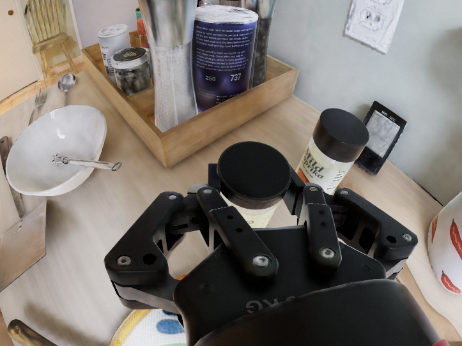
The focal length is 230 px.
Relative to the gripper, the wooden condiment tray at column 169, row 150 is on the left.
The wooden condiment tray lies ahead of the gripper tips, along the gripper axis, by 87 mm.
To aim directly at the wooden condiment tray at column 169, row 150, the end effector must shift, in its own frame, down.
